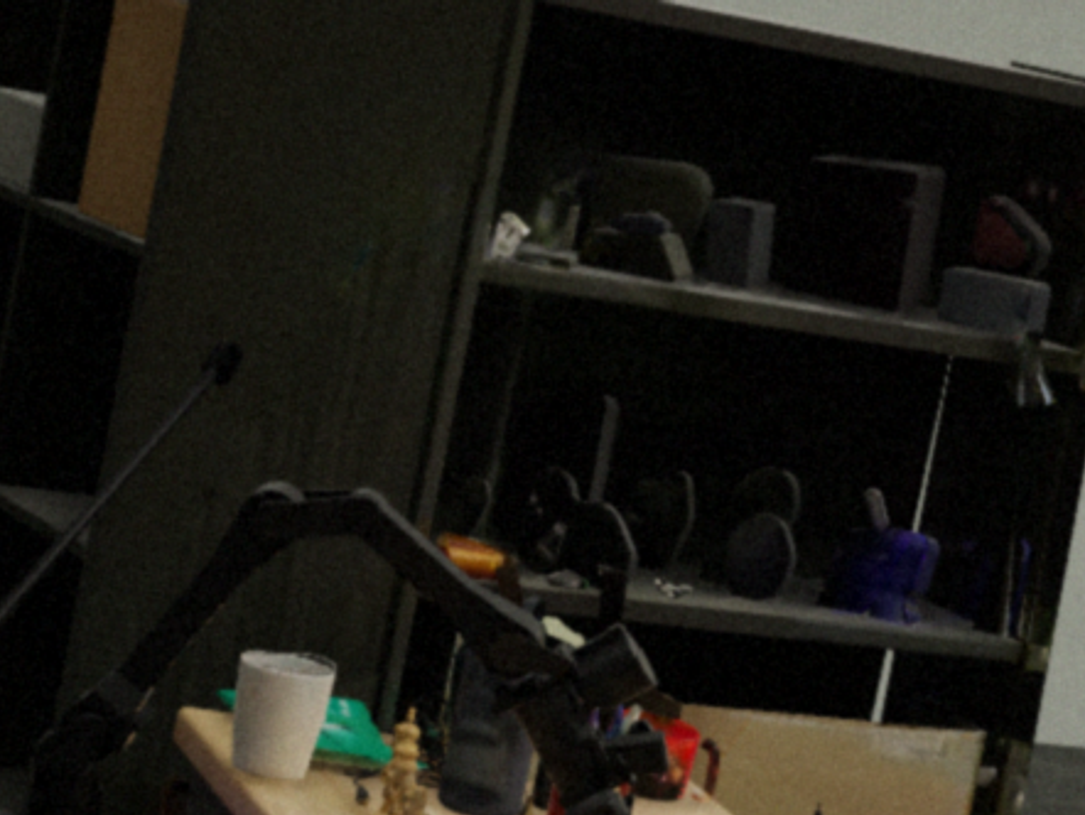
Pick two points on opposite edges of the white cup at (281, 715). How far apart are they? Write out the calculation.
Physical size ~ 9.2 cm
Opposite edges: (233, 708), (321, 722)
Size in the image = sqrt((321 - 233)**2 + (722 - 708)**2) = 89 px
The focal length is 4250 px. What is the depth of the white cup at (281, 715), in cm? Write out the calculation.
Distance = focal length * physical size / size in the image = 4250 * 9.2 / 89 = 439.3 cm
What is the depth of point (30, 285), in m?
5.115
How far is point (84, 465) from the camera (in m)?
5.204
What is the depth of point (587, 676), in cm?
393.6
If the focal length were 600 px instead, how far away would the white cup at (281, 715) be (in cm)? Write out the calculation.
Distance = focal length * physical size / size in the image = 600 * 9.2 / 89 = 62.0 cm
